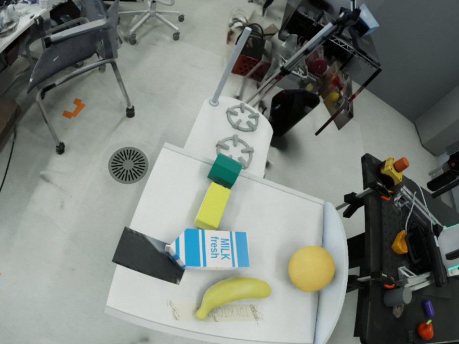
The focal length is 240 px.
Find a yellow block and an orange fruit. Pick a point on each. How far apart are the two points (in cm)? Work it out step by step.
Yellow block: at (208, 213), depth ≈ 29.3 cm
Orange fruit: at (305, 272), depth ≈ 28.5 cm
Gap in the image plane ≈ 14.5 cm
Depth gap = 29.3 - 28.5 = 0.8 cm
Straight-line distance = √(gap in the image plane² + depth gap²) = √(14.5² + 0.8²) = 14.5 cm
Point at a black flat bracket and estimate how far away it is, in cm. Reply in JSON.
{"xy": [420, 245], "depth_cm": 57.4}
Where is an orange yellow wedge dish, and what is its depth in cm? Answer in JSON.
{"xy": [397, 244], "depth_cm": 57.2}
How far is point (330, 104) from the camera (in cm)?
202.1
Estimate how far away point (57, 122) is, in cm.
99.1
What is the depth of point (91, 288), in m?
0.763
